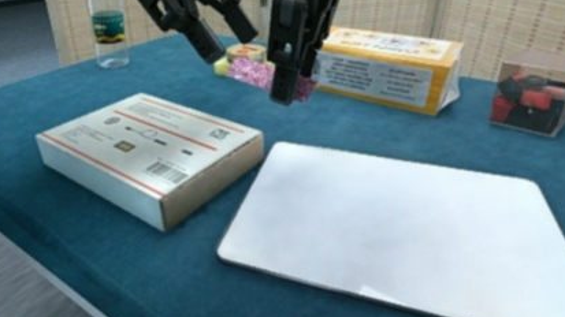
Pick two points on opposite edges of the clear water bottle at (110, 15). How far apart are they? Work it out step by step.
Real size: about 5.8 cm
Edge pixels: (91, 18), (123, 14)
Apparent size = sqrt((123 - 91)^2 + (18 - 14)^2) = 32 px
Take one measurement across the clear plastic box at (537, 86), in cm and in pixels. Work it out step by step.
Real size: about 11.1 cm
Edge pixels: (527, 131), (546, 52)
Apparent size = sqrt((546 - 527)^2 + (131 - 52)^2) = 81 px
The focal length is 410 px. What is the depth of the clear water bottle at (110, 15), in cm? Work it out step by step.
Distance from the camera = focal length * real size / apparent size = 410 * 5.8 / 32 = 74.3 cm
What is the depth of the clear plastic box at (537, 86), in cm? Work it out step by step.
Distance from the camera = focal length * real size / apparent size = 410 * 11.1 / 81 = 56.2 cm
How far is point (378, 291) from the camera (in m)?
0.310
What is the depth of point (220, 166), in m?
0.418
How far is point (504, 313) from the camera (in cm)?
29.1
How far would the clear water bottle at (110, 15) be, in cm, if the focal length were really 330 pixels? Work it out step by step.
Distance from the camera = focal length * real size / apparent size = 330 * 5.8 / 32 = 59.8 cm
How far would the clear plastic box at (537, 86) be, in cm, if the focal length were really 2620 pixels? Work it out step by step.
Distance from the camera = focal length * real size / apparent size = 2620 * 11.1 / 81 = 359.0 cm
